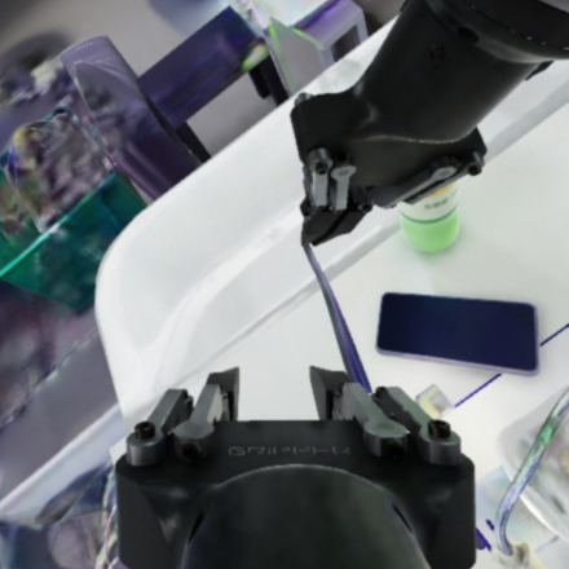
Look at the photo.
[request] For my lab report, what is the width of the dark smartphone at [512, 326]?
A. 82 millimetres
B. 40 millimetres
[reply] A
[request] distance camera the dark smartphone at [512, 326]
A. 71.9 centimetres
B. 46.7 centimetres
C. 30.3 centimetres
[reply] B
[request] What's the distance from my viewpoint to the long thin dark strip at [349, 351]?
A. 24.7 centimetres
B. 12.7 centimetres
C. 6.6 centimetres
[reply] A
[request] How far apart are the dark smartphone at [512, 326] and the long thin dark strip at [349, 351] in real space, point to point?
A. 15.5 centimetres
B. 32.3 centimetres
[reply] B
